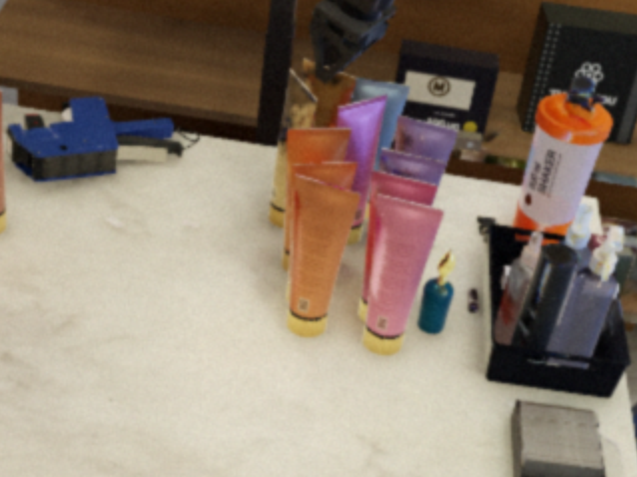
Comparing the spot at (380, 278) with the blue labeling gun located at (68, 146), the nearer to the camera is the spot at (380, 278).
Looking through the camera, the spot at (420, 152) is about 1.4 m away.
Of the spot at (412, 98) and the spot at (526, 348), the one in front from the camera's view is the spot at (526, 348).
